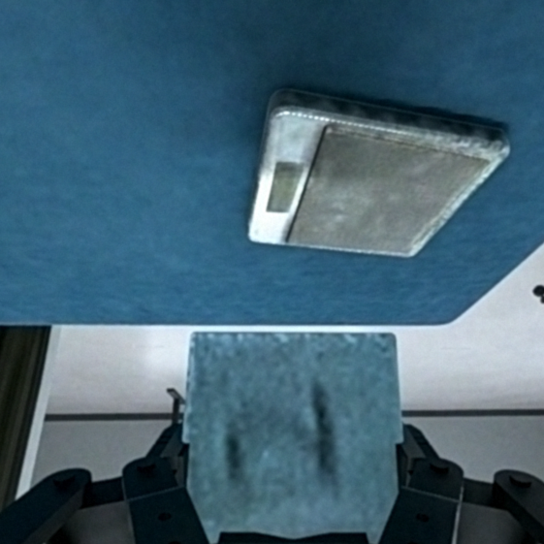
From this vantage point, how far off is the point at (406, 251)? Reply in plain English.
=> It's about 275 millimetres away.
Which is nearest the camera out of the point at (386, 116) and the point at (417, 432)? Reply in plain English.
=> The point at (417, 432).
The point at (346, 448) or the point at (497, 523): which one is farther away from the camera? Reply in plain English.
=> Looks like the point at (346, 448).
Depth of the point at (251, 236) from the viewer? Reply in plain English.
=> It's 267 millimetres away.
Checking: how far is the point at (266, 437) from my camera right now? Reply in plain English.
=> 117 millimetres from the camera.
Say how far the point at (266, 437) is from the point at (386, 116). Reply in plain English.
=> Around 152 millimetres, point to point.
